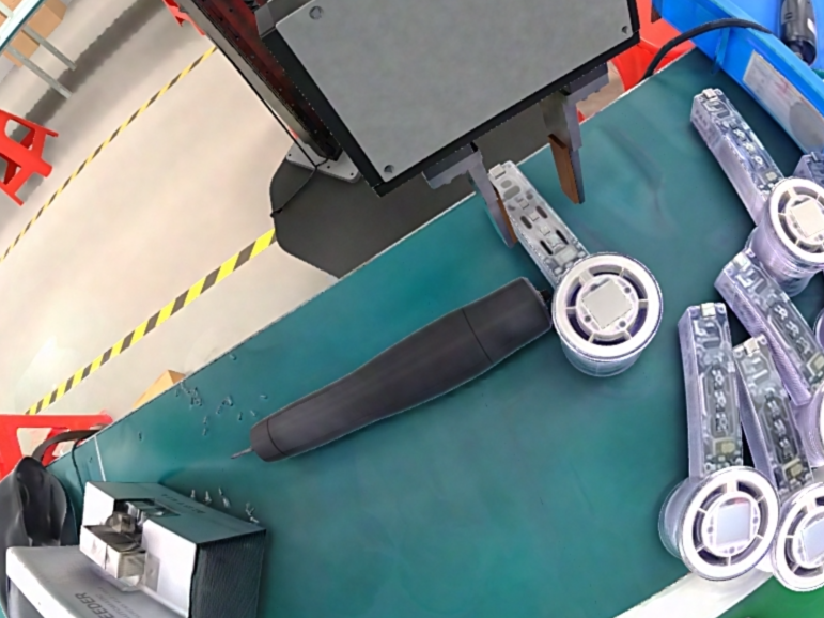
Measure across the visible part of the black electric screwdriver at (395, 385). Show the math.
Actual size ≈ 3.8 cm
Edge pixels: (378, 355), (408, 409)
Size in the image = √((408 − 378)² + (409 − 355)²) = 62 px
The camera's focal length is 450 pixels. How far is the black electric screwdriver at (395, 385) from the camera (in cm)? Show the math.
Distance from the camera = focal length × actual size ÷ size in the image = 450 × 3.8 ÷ 62 = 27.6 cm
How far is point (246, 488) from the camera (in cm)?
29.5
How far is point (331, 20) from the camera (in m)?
0.130
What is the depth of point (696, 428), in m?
0.181
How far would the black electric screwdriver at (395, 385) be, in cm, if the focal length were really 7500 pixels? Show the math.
Distance from the camera = focal length × actual size ÷ size in the image = 7500 × 3.8 ÷ 62 = 459.7 cm
